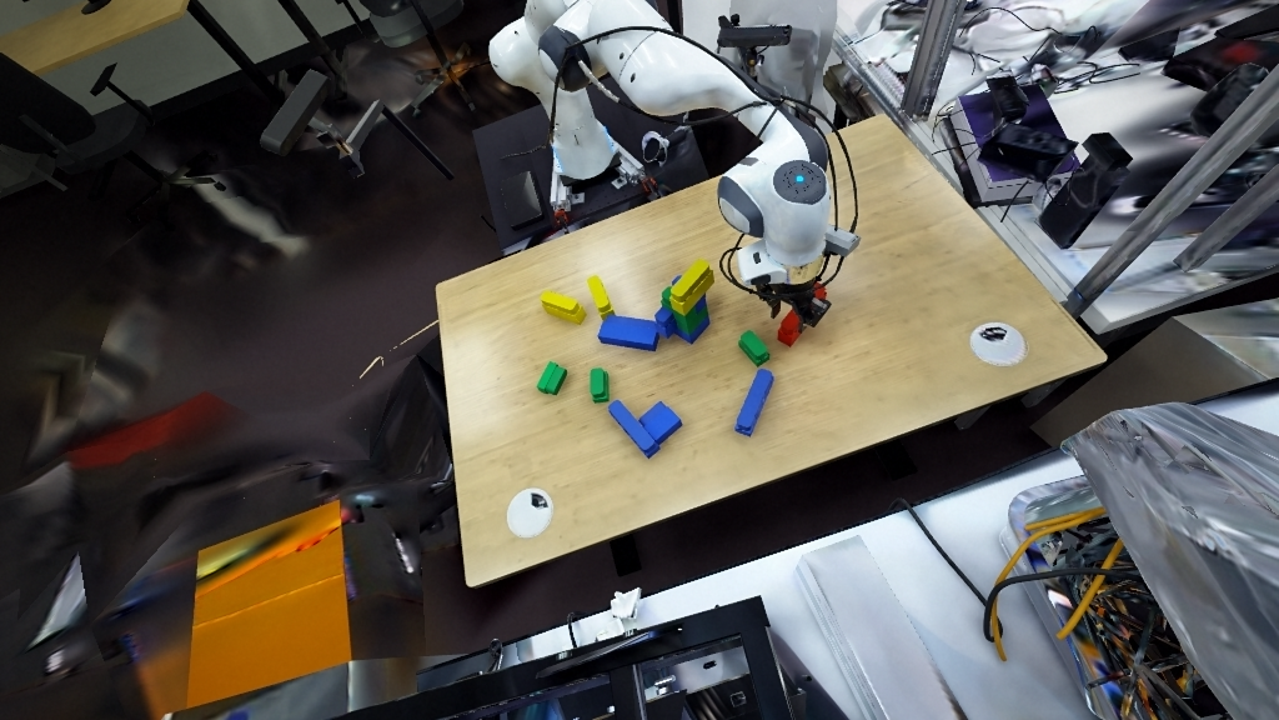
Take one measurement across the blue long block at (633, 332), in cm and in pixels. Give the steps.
True size ≈ 13.1 cm
Edges: (601, 327), (659, 336)
Size in pixels = √((659 - 601)² + (336 - 327)²) = 59 px
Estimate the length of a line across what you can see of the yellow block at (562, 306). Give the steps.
True size ≈ 10.9 cm
Edges: (541, 299), (586, 315)
Size in pixels = √((586 - 541)² + (315 - 299)²) = 48 px
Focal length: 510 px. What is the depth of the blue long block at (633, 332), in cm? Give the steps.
Distance = focal length × true size / size in pixels = 510 × 13.1 / 59 = 113.2 cm
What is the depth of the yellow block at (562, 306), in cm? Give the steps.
Distance = focal length × true size / size in pixels = 510 × 10.9 / 48 = 115.8 cm
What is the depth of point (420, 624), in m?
1.673
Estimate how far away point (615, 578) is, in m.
1.613
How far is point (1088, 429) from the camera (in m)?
0.540
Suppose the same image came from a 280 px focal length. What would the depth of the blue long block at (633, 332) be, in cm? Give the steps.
Distance = focal length × true size / size in pixels = 280 × 13.1 / 59 = 62.2 cm
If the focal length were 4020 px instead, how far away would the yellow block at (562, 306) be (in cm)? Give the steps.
Distance = focal length × true size / size in pixels = 4020 × 10.9 / 48 = 912.9 cm
